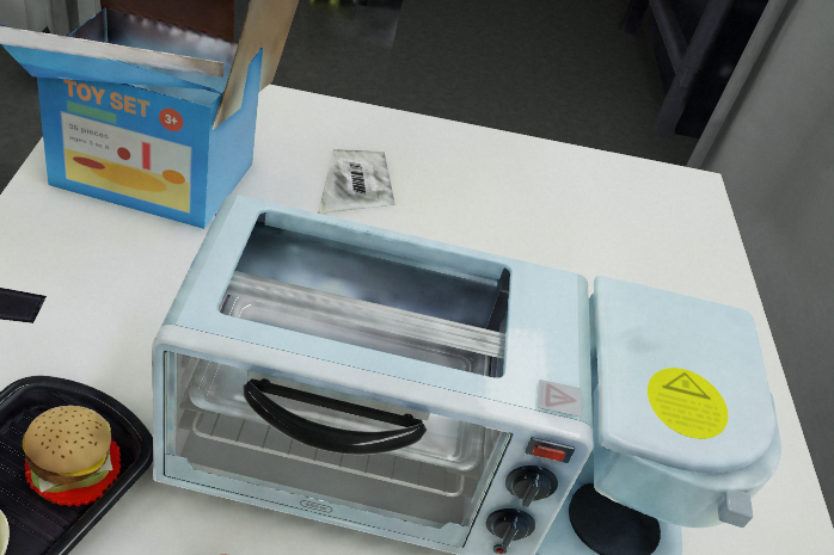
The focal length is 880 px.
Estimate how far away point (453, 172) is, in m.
1.18
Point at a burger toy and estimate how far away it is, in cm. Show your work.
Location: (61, 470)
Opposite edges: (71, 406), (71, 504)
Size in the image = 504 - 406 = 98 px
True size ≈ 8.0 cm
Distance from the camera = focal length × true size / size in the image = 880 × 8.0 / 98 = 71.8 cm
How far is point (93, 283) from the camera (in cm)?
93.1
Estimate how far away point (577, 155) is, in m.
1.26
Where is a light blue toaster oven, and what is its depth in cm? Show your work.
Location: (598, 474)
Opposite edges: (157, 332), (769, 479)
Size in the image = √((769 - 157)² + (479 - 332)²) = 629 px
True size ≈ 43.9 cm
Distance from the camera = focal length × true size / size in the image = 880 × 43.9 / 629 = 61.4 cm
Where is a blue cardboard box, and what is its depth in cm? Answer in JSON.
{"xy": [122, 103], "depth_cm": 93.5}
